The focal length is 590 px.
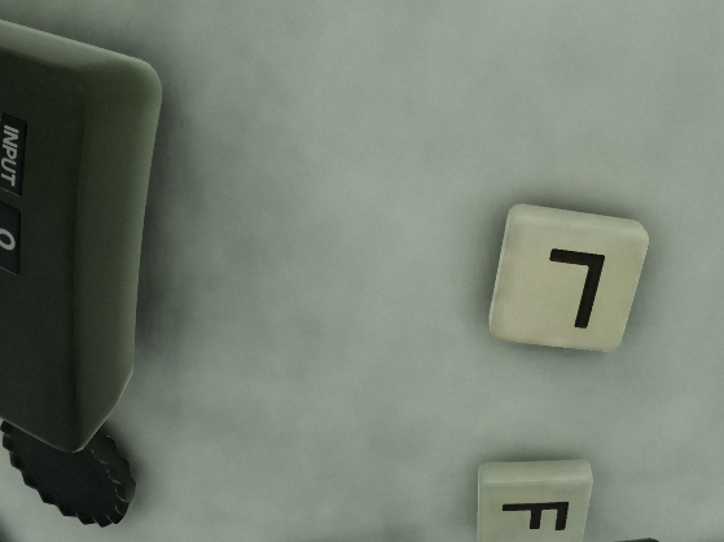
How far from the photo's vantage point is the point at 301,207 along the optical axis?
0.08 metres

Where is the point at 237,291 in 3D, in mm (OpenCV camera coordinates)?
(-19, 3, 91)

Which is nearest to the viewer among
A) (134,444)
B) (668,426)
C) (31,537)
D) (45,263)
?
(45,263)

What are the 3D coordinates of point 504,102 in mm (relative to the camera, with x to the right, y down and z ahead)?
(18, -22, 72)

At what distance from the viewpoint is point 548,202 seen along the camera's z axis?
0.08 m

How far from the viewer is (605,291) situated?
0.245 feet

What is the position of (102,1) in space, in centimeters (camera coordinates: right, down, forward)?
(-4.0, -3.8, 7.6)

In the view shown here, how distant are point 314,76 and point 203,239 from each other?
0.03 m

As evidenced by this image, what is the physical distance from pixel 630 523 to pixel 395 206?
7.7cm

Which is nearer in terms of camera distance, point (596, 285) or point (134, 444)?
point (596, 285)

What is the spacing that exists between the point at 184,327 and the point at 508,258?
0.05 meters

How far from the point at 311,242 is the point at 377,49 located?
0.03m

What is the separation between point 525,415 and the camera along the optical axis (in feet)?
0.30

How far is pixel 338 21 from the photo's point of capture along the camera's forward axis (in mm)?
72

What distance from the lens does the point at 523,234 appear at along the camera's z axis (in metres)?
0.07

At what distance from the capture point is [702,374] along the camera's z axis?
8.4 centimetres

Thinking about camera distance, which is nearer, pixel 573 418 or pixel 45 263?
pixel 45 263

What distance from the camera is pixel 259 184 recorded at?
0.08 m

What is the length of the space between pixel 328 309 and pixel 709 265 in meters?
0.06

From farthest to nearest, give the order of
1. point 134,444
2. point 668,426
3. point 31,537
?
1. point 31,537
2. point 134,444
3. point 668,426

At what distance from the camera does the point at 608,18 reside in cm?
6.5

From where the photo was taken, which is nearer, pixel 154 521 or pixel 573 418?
pixel 573 418
